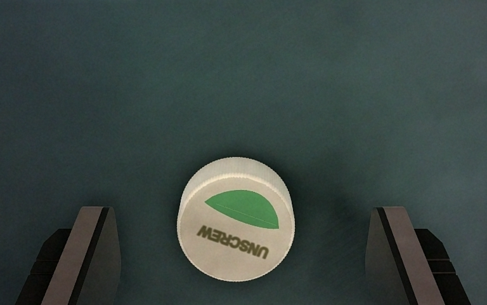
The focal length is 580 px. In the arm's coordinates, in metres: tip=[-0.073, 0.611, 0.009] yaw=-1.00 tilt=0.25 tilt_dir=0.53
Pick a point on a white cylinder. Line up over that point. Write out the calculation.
White cylinder: at (231, 198)
Spot straight below the gripper: (242, 223)
Offset right in the picture ≈ -0.002 m
Offset up in the picture ≈ 0.007 m
Picture right, in the arm's axes = (cos(yaw), sin(yaw)) = (cos(-1.00), sin(-1.00)) = (0.540, -0.841)
Picture up, in the arm's axes = (-sin(yaw), cos(yaw)) = (0.841, 0.540)
Move = offset right * picture right + offset up * picture up = -0.002 * (0.540, -0.841) + 0.007 * (0.841, 0.540) = (0.005, 0.005) m
New position = tip + move = (-0.073, 0.611) + (0.005, 0.005) = (-0.068, 0.616) m
Distance to move = sqrt(0.005^2 + 0.005^2) = 0.007 m
Lined up before the move (within 0.02 m)? 0.007 < 0.02, so yes
